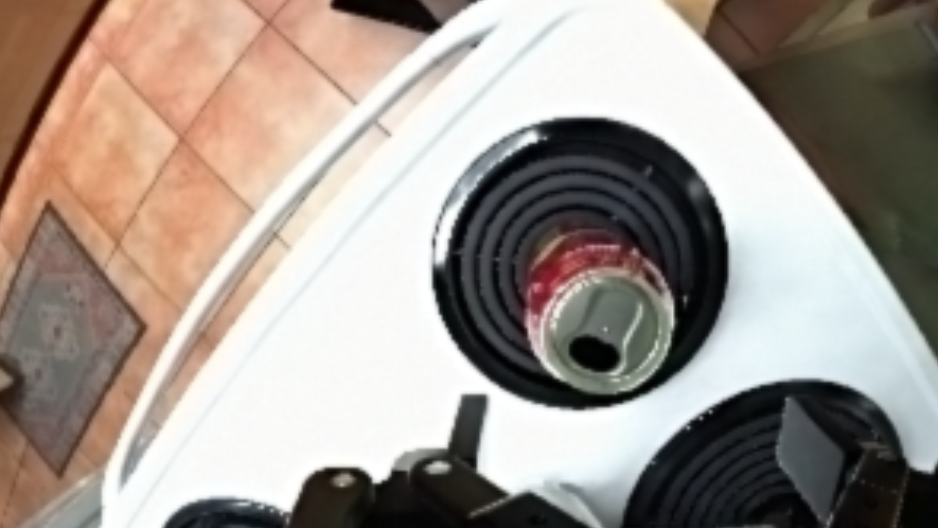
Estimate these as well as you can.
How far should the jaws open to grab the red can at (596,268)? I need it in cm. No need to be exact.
About 6 centimeters
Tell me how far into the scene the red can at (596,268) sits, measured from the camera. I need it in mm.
About 236 millimeters
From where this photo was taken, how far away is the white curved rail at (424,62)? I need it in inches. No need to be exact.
About 15 inches
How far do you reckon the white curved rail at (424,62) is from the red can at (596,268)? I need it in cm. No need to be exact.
About 25 centimeters
